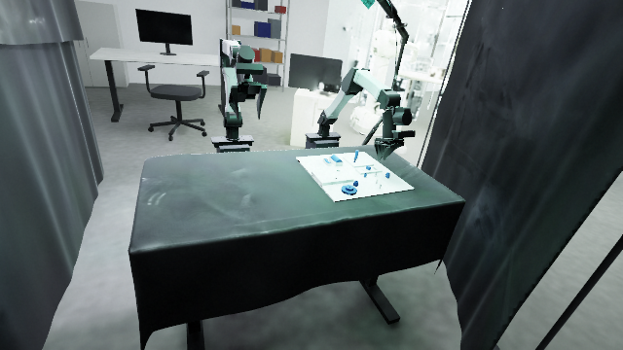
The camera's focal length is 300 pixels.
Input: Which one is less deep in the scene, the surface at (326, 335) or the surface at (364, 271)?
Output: surface at (364, 271)
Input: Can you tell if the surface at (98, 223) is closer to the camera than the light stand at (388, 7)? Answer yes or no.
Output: No.
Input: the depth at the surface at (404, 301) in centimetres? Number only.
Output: 165
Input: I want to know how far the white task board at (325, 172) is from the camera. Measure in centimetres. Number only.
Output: 125
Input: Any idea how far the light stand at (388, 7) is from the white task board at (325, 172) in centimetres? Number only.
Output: 74
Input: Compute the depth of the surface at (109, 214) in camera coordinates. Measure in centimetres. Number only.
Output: 202
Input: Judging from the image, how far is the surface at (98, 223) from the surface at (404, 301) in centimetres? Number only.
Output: 197
